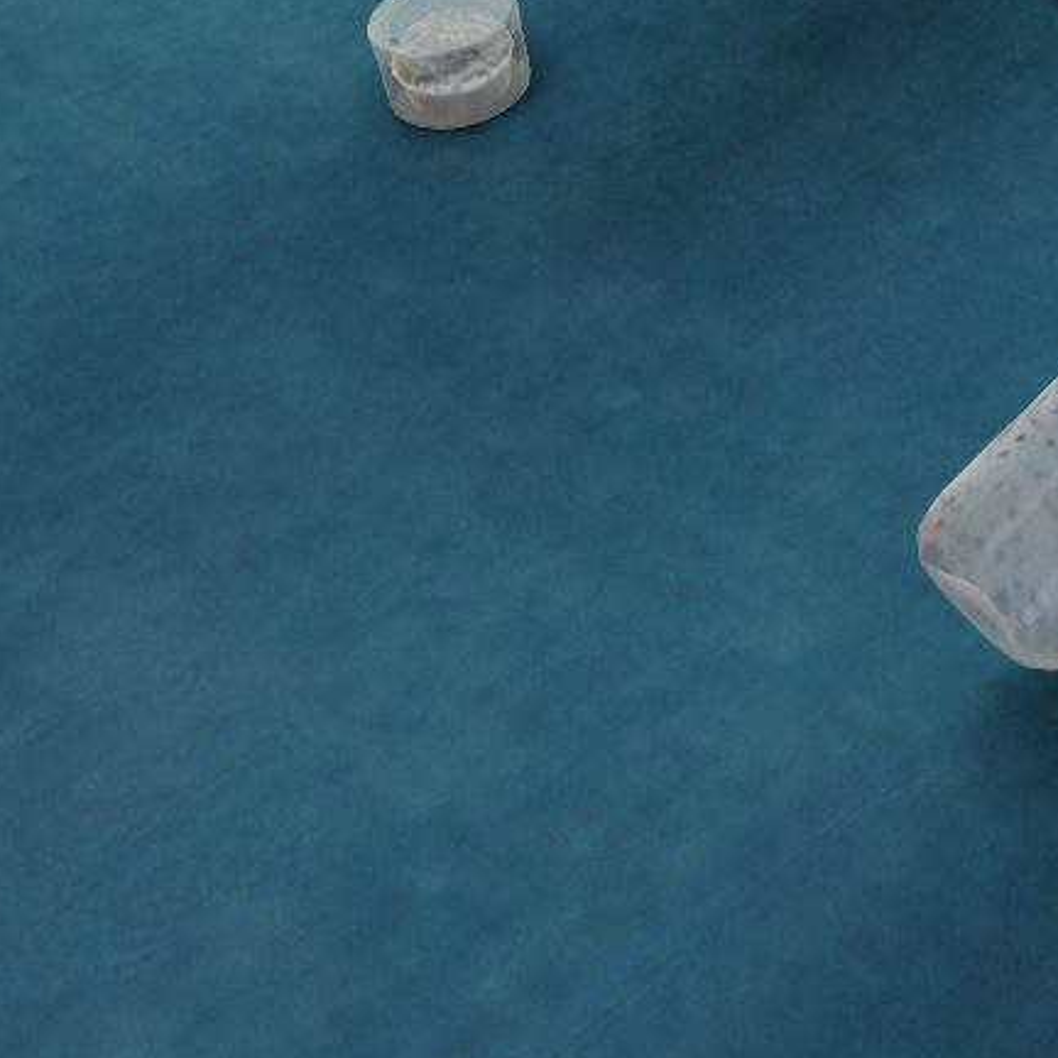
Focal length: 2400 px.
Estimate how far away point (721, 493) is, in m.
0.805
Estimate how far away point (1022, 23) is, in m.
0.955
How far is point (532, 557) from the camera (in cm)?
80.0
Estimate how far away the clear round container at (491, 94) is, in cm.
96.7
